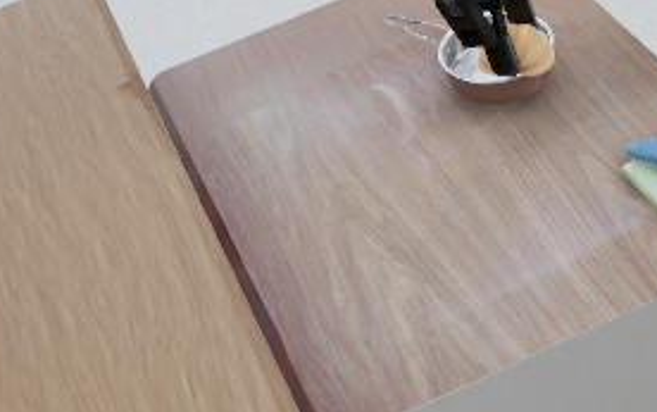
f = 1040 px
Q1. How far off is pixel (279, 313) from the orange halved fruit at (534, 53)?
A. 152 mm
B. 286 mm
A1. B

Q2. Could you check if pixel (472, 184) is closer to the camera than 500 mm?
A. Yes
B. No
A2. B

Q3. Answer this for the image: pixel (279, 313) closer to the camera than pixel (301, 105)?
A. Yes
B. No
A3. A

